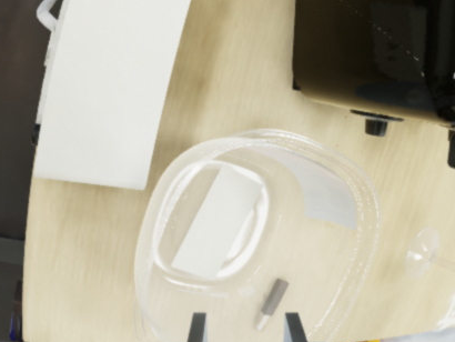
- The gripper must shift which way to line up with the white box located at (x=127, y=80), left or right? Tell me briefly.
- Left, that's it.
- How far are the gripper fingertips from the spot at (x=283, y=124)? Answer in a sentence.
- That's about 21.2 centimetres.
- What direction, left or right, puts the gripper in line with the spot at (x=68, y=251)? Tell me briefly.
- Easy: left.
- Using the camera on my hand, how far up or down is the white box located at (x=127, y=80) from where I point? Answer in a sentence.
- Offset is 13.4 centimetres up.
- Can you tell how far the white box located at (x=127, y=80) is from the camera? Tell me briefly.
- About 22.2 centimetres from the camera.
